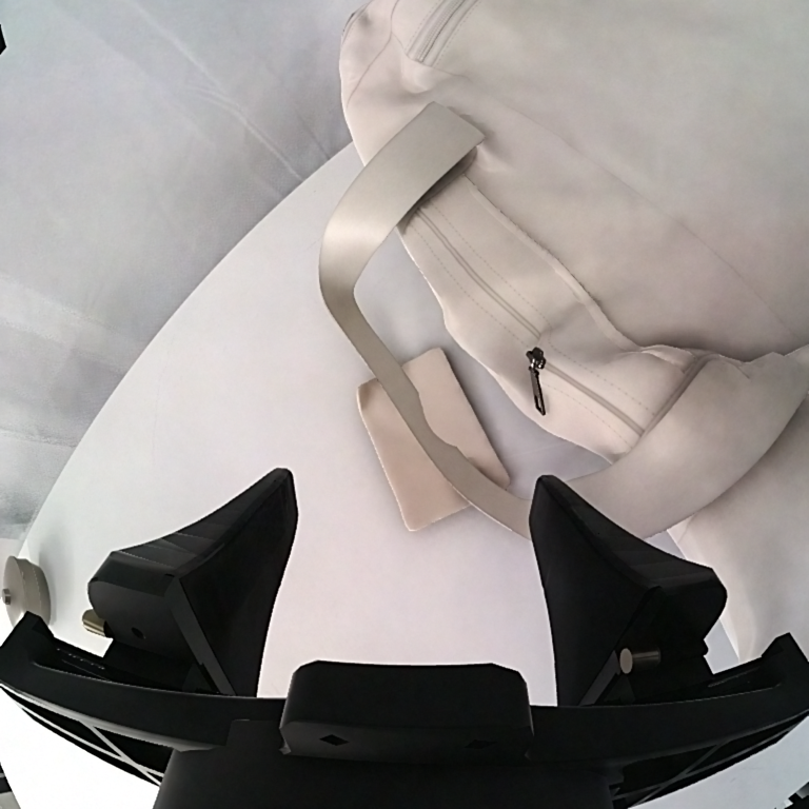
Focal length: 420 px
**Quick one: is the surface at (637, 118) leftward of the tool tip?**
Nope

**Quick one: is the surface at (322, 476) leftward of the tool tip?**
Yep

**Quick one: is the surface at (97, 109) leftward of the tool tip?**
Yep

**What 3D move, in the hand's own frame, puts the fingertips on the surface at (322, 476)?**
7.0 cm to the left; 10.1 cm down; 16.4 cm forward

